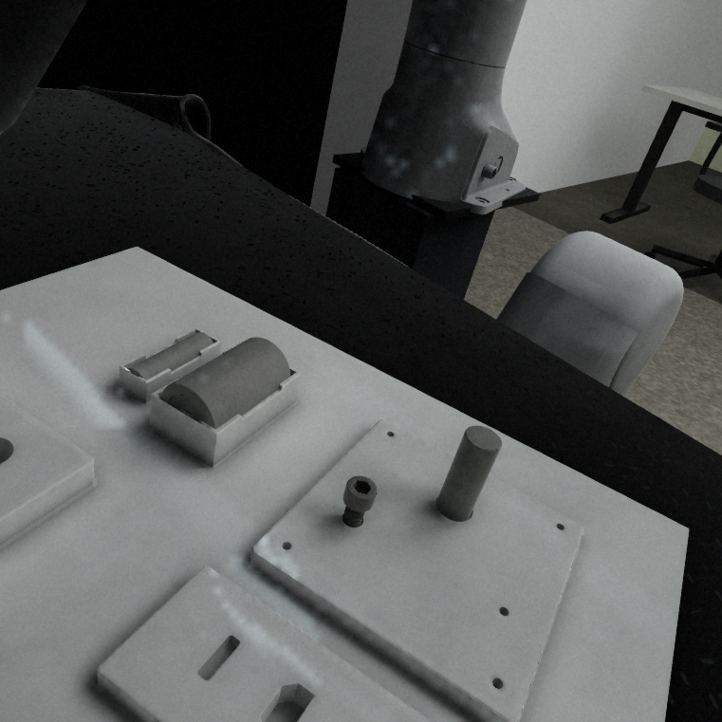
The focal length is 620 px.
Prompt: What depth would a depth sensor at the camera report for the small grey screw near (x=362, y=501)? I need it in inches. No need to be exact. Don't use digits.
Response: ten inches

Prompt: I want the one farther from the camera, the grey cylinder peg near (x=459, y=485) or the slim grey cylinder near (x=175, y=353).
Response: the slim grey cylinder

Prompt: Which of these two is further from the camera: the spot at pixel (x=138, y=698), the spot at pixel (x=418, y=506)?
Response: the spot at pixel (x=418, y=506)

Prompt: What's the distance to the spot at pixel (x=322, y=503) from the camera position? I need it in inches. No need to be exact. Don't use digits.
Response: ten inches

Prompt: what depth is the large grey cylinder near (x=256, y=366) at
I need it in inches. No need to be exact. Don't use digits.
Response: twelve inches

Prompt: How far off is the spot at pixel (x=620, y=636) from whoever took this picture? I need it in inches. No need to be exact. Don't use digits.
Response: ten inches

